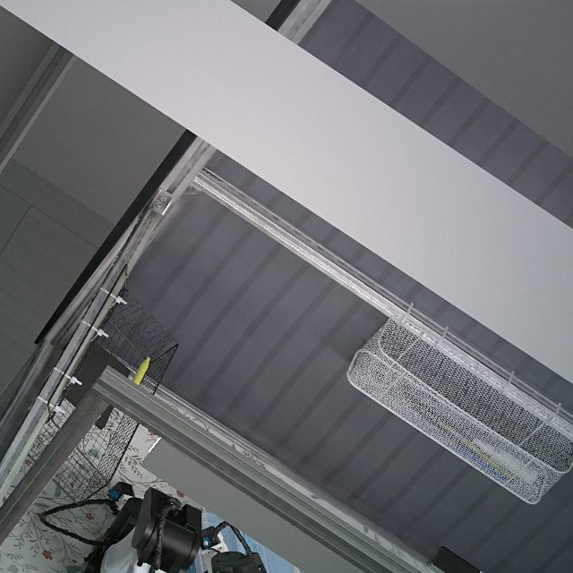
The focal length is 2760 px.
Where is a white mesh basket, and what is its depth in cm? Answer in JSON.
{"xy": [450, 407], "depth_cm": 476.0}
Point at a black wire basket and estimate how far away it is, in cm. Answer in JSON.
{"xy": [101, 332], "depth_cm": 442.1}
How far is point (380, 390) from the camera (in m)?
4.703
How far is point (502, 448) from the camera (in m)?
4.830
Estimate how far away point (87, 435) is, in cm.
480.6
